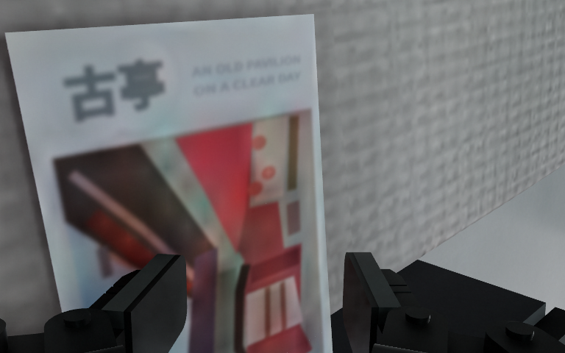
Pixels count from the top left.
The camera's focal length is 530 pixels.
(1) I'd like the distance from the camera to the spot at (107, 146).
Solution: 13.2 centimeters.
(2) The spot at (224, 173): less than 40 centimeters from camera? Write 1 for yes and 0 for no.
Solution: 1
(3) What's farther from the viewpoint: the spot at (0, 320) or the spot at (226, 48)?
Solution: The spot at (226, 48).
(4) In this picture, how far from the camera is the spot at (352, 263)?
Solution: 13.8 centimeters.
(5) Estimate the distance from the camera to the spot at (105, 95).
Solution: 12.9 centimeters.
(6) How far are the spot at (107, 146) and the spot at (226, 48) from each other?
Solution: 4.4 centimeters.
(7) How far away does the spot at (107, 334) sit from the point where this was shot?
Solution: 9.9 centimeters.
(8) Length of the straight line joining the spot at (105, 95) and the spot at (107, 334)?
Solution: 5.9 centimeters.
